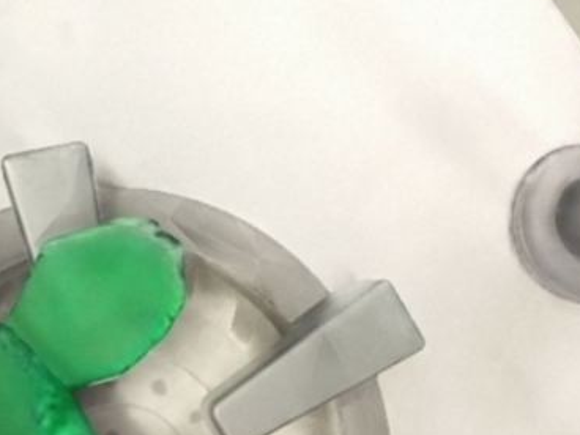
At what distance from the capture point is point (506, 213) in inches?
6.40

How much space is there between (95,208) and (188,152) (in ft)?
0.136

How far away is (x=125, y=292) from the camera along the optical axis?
0.086m

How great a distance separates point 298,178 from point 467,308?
0.191ft

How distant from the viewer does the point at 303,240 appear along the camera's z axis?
13.7 centimetres

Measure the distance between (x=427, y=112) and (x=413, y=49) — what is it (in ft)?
0.059

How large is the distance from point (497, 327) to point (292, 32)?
0.098 m

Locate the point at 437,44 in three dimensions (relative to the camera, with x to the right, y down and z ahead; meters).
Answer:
(0.035, -0.044, 0.165)

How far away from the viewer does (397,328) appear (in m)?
0.112

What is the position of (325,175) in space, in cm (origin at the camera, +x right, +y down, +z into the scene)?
(0.6, -0.9, 14.3)

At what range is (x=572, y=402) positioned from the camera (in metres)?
0.158

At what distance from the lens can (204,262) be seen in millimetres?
116

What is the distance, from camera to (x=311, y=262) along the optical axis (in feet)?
0.448

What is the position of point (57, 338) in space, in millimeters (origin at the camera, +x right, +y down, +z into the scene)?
(-42, 22, 79)

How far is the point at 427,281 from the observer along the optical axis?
14.9cm

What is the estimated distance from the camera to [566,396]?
0.158 meters
